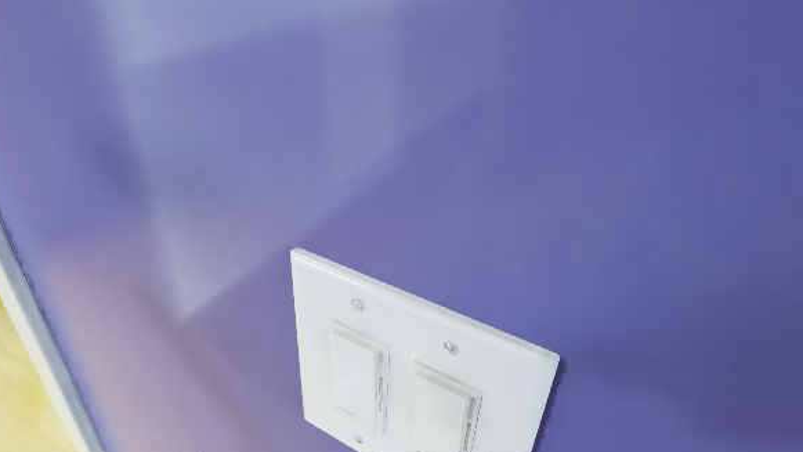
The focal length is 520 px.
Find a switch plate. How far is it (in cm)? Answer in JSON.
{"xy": [471, 351], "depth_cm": 21.1}
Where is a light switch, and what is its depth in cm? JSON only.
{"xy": [430, 437], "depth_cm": 24.9}
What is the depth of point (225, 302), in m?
0.316
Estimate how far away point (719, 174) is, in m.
0.138
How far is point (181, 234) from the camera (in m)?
0.308
